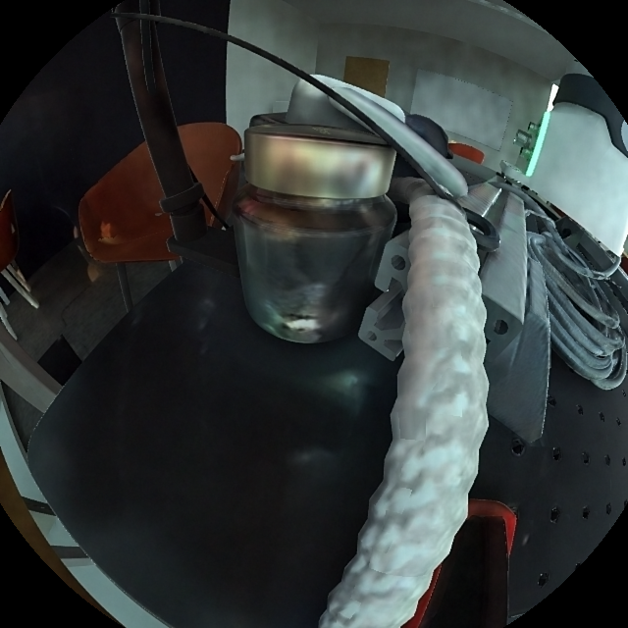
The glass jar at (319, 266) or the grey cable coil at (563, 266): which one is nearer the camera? glass jar
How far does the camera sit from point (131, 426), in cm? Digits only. 6.9
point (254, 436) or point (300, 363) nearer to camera point (254, 436)
